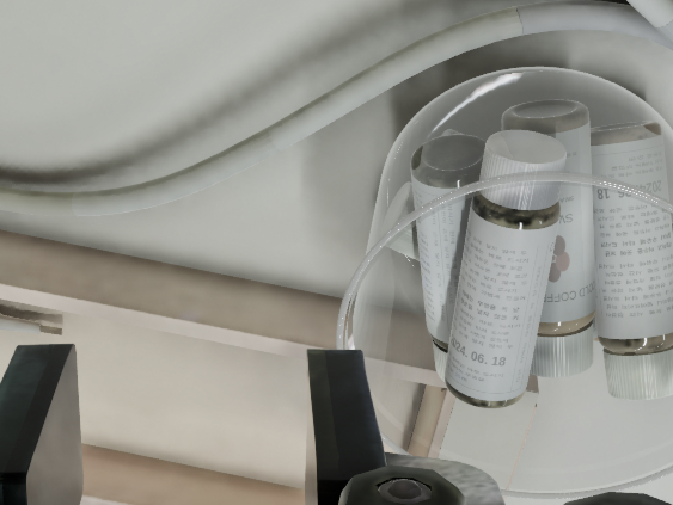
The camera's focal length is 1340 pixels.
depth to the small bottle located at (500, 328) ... 37 cm.
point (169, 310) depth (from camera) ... 44 cm.
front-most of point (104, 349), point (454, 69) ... Point (454, 69).
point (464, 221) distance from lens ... 37 cm.
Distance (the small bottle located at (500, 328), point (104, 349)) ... 17 cm.
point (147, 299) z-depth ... 44 cm.
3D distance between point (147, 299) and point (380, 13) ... 12 cm.
